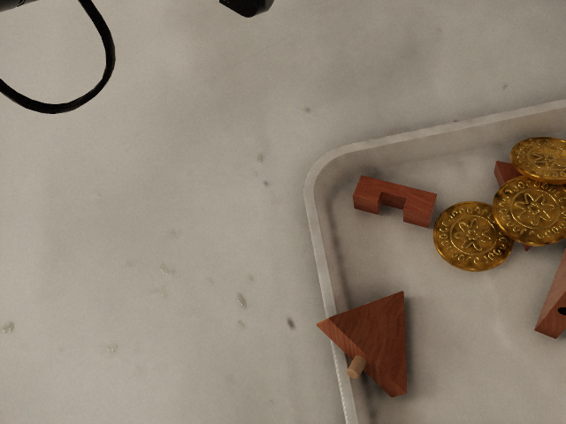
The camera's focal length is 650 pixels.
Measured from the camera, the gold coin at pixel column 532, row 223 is 277 millimetres away.
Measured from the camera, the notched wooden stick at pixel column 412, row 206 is 291 millimetres away.
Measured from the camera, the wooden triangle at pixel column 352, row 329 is 254 millimetres away.
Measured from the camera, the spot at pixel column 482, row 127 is 305 millimetres away.
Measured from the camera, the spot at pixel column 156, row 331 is 296 millimetres away.
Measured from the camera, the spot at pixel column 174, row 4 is 408 millimetres away.
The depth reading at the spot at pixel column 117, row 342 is 297 millimetres.
